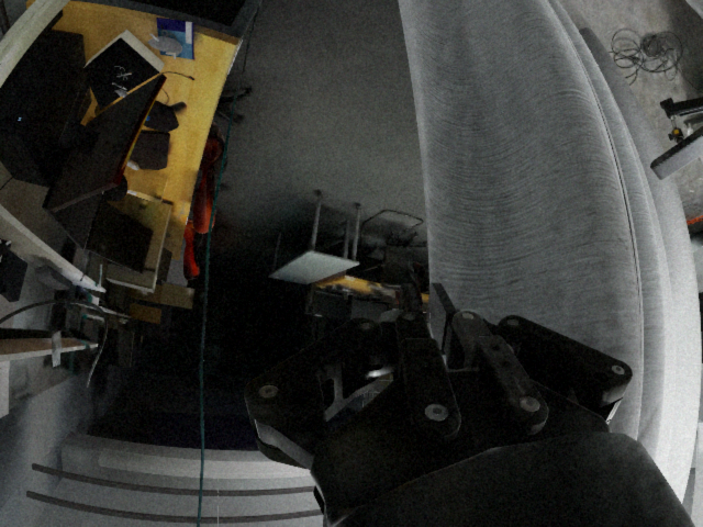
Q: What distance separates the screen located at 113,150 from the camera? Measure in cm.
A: 69.0 centimetres or so.
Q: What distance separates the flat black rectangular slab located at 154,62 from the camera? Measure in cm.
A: 88.1 centimetres or so.
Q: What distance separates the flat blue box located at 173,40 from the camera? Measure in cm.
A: 81.5 centimetres or so.
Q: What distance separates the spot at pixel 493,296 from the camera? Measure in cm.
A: 21.6 centimetres or so.
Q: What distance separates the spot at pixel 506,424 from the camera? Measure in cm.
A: 7.0 centimetres or so.
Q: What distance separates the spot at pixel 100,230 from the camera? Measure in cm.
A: 148.6 centimetres or so.
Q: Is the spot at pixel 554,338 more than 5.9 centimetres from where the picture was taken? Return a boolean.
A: True
